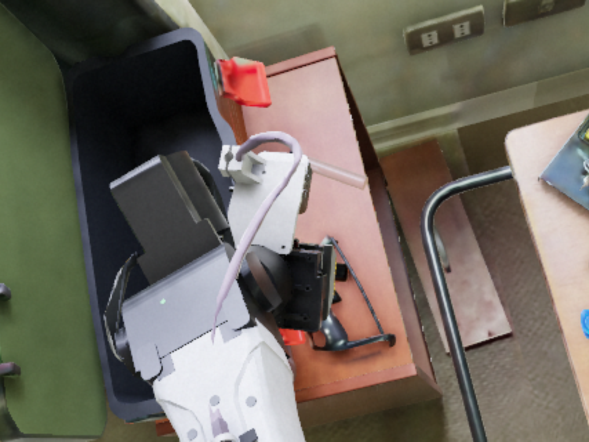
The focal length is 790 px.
What's the spatial distance between the soldering iron stand located at (570, 162) and the spot at pixel (13, 82)?
Answer: Approximately 53.3 cm.
Give me the depth of the soldering iron stand located at (570, 162).
Answer: It's about 72.9 cm away.
What is the depth value of the clear tube located at (341, 173)?
Answer: That's 92.6 cm.
Need the farther of the spot at pixel (200, 301) and the spot at pixel (13, 82) from the camera.
Answer: The spot at pixel (13, 82) sits farther back.
Tell me the distance between the camera and the spot at pixel (341, 134).
Answer: Roughly 95.5 cm.
please estimate depth for the spot at pixel (162, 257)
Answer: Close to 47.5 cm.
What distance is the spot at pixel (79, 207) from the camera at?
Answer: The spot at pixel (79, 207) sits about 83.0 cm away.
